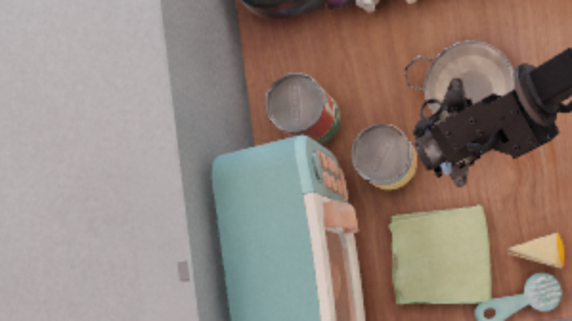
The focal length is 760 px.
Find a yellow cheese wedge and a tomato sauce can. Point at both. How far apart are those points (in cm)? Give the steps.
Yellow cheese wedge: at (550, 245), depth ≈ 80.0 cm
Tomato sauce can: at (299, 104), depth ≈ 82.5 cm
Offset across the image ≈ 30.6 cm
Depth offset = 82.5 - 80.0 = 2.5 cm
Total distance = √(offset across the image² + depth offset²) = √(30.6² + 2.5²) = 30.7 cm
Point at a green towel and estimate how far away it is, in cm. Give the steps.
Location: (437, 249)
Opposite edges: (392, 260), (489, 253)
Size in the image = √((489 - 392)² + (260 - 253)²) = 97 px
Real size ≈ 10.8 cm
Depth = focal length × real size / size in the image = 760 × 10.8 / 97 = 84.6 cm
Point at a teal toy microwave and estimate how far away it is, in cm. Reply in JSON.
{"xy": [286, 306], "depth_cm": 73.4}
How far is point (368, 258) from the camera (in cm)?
87.6
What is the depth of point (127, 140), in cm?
169.2
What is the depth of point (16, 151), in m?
1.75
